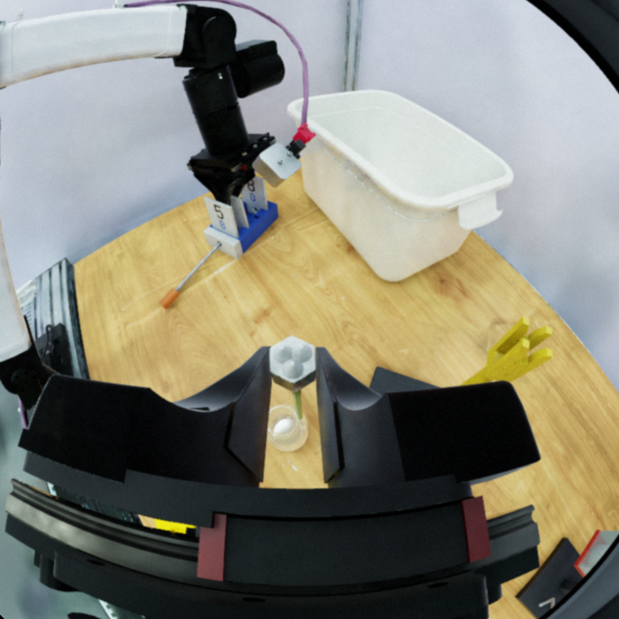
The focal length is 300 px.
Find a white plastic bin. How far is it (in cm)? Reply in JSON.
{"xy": [368, 151], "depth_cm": 58.6}
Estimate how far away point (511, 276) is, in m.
0.470
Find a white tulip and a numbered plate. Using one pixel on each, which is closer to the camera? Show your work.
White tulip: pixel (296, 371), depth ~ 11.9 cm
Numbered plate: pixel (229, 226), depth ~ 45.0 cm
Compare the depths: 11.9 < 45.0
Closer: white tulip
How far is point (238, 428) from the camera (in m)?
0.078
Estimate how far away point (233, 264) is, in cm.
47.6
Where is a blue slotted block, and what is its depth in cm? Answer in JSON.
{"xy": [237, 244], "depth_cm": 45.9}
